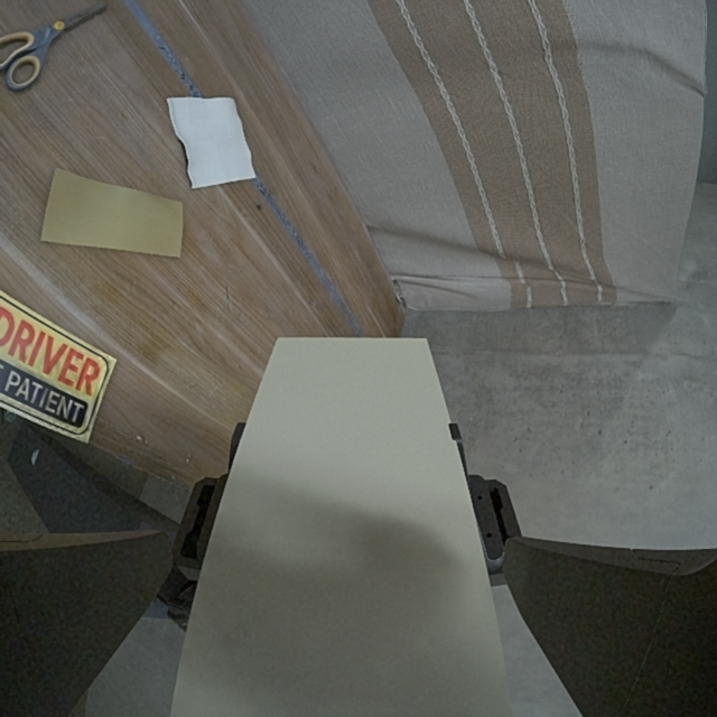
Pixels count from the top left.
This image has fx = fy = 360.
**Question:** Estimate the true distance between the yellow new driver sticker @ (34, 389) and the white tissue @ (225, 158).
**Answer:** ~42.3 cm

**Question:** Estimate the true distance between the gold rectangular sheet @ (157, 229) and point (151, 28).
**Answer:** ~32.6 cm

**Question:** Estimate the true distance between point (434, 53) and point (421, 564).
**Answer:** ~73.1 cm

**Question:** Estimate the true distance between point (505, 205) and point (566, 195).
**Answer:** ~14.7 cm

